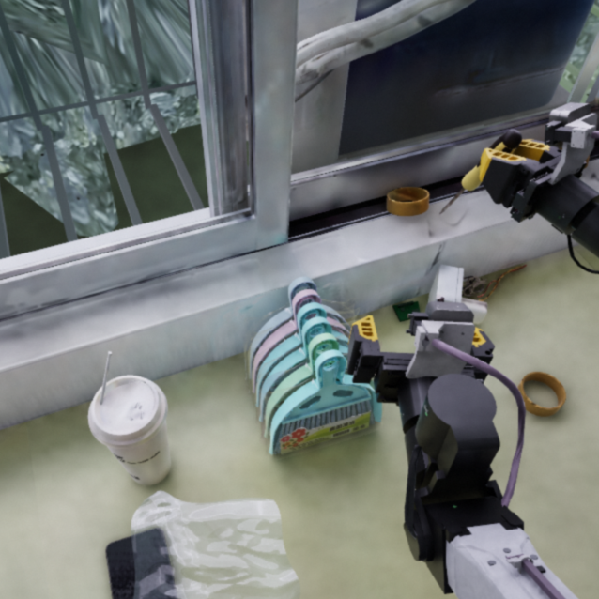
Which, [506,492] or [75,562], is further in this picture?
[75,562]

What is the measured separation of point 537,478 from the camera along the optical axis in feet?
2.696

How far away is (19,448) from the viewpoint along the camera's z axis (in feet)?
2.658

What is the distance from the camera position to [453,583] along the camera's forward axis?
461mm

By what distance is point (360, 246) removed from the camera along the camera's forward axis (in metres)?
0.903

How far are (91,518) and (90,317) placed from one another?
0.886 feet

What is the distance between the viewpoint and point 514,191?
0.707m

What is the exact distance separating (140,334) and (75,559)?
0.299 m

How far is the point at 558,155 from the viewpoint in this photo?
2.316 ft

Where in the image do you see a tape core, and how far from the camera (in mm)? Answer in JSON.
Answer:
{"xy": [534, 407], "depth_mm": 870}

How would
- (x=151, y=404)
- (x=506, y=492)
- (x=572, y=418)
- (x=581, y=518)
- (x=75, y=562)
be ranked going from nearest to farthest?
(x=506, y=492) < (x=151, y=404) < (x=75, y=562) < (x=581, y=518) < (x=572, y=418)

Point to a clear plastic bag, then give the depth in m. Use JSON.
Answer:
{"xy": [236, 559], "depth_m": 0.727}

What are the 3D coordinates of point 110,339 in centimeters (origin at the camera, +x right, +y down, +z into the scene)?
(-25.8, 5.4, 77.4)

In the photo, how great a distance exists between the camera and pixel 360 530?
30.06 inches

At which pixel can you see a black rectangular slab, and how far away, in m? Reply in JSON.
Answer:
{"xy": [119, 551], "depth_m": 0.722}

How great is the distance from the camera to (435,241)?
917 millimetres

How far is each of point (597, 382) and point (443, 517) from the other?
0.563 meters

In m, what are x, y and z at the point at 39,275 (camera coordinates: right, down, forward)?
(-0.344, -0.032, 0.750)

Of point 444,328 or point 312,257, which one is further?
point 312,257

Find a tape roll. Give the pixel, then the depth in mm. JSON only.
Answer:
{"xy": [418, 206], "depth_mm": 930}

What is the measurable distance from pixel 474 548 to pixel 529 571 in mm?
50
